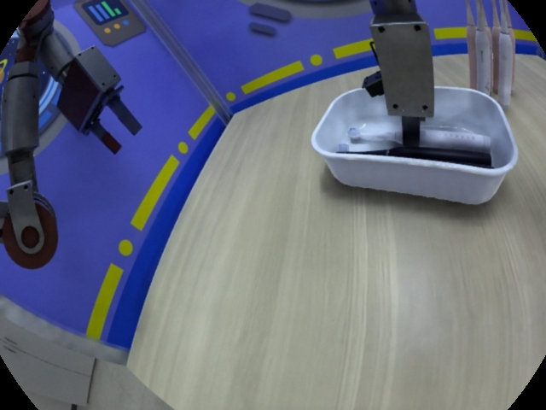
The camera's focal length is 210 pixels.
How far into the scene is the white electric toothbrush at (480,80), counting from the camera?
Roughly 18.1 cm.
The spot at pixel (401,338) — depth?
Roughly 13.7 cm.
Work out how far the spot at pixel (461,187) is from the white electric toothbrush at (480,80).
Roughly 23.2 cm.
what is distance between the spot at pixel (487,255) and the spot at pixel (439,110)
Roughly 20.7 cm.
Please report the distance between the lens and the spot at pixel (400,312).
Roughly 15.2 cm.
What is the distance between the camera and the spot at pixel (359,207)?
Roughly 24.1 cm.
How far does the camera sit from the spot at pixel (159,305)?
Roughly 30.1 cm.
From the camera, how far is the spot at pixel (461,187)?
Roughly 14.9 cm.
